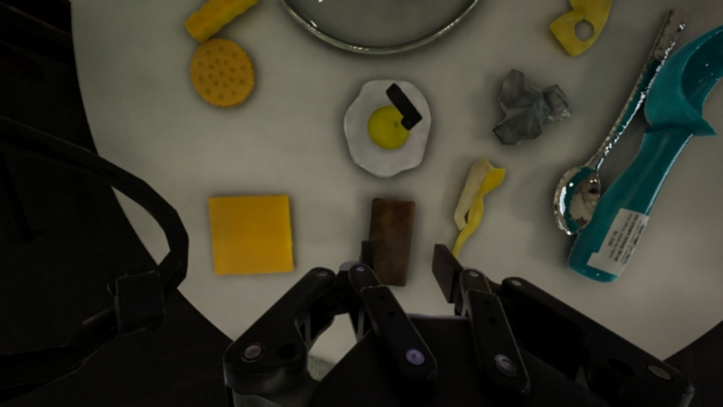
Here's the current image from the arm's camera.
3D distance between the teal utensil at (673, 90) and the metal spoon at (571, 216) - 0.094 meters
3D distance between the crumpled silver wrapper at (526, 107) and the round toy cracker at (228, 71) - 0.212 meters
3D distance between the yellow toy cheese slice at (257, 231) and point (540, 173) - 0.228 meters
